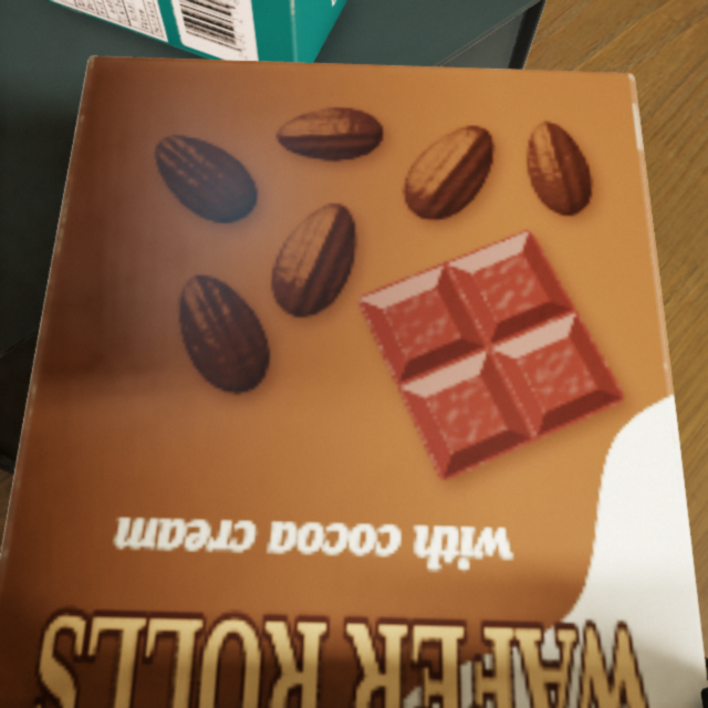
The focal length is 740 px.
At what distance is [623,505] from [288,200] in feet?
0.175

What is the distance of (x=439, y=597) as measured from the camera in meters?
0.078

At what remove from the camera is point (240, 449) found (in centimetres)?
8.2

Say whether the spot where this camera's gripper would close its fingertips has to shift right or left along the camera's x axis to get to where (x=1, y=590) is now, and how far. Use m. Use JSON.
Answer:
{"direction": "left", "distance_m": 0.035}

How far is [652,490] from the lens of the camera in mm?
82

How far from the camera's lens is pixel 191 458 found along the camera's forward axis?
0.082m

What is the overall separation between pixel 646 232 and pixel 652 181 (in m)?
0.197

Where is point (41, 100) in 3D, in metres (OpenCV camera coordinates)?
(-0.073, -0.059, 0.174)

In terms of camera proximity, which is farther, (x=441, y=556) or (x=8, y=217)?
(x=8, y=217)

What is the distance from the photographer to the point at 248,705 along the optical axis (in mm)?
74

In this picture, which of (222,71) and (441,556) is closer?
(441,556)

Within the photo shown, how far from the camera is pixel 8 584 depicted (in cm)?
7.7

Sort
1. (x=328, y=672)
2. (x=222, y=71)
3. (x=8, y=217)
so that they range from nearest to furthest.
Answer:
(x=328, y=672), (x=222, y=71), (x=8, y=217)

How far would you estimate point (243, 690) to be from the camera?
74mm

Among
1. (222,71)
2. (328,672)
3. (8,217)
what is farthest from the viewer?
(8,217)

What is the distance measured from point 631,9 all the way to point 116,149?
27.2 cm

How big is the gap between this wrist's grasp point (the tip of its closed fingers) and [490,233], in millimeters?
58

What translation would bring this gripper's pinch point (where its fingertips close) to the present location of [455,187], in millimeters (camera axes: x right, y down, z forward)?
(14, -61, 4)

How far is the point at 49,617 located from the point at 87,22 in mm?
155

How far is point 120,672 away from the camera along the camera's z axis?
0.245 feet

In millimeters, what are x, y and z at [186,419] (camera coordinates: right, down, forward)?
(-19, 7, 83)

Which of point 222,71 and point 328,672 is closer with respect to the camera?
point 328,672

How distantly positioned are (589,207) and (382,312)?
3.0cm

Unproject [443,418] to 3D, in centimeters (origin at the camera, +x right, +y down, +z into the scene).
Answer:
(1.0, 0.7, 8.4)

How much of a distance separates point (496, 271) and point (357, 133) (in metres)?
0.026

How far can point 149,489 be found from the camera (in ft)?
0.265
